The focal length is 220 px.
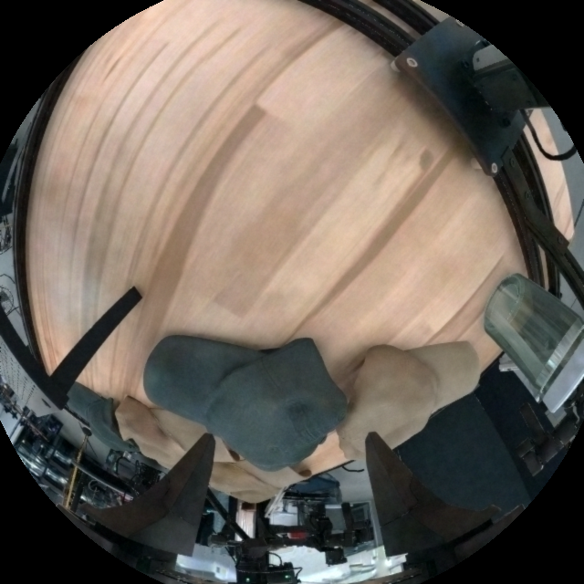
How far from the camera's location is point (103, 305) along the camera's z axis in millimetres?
187

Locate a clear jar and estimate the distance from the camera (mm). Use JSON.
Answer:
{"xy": [517, 330], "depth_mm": 140}

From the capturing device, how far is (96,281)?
0.173 meters

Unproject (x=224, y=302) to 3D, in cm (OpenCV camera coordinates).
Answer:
(-5.9, 0.9, 18.7)

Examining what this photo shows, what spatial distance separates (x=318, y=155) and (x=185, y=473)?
20.0 cm

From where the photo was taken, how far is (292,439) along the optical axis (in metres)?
0.148

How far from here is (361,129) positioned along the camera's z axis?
12.4cm

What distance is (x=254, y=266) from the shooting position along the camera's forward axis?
173mm

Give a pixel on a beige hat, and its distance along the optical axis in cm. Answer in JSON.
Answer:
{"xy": [384, 385], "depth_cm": 17.3}

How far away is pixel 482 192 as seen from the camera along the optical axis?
139 millimetres

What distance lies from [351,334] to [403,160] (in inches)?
6.44

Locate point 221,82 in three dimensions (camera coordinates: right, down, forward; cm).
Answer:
(-5.2, -15.5, 10.4)

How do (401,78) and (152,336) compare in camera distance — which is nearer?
(401,78)

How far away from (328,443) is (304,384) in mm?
254

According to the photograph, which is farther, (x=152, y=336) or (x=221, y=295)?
(x=152, y=336)

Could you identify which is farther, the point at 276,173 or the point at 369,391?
the point at 369,391

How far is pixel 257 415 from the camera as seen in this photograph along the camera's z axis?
0.163 meters

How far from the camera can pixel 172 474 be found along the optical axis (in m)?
0.061

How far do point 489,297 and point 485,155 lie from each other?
170 mm
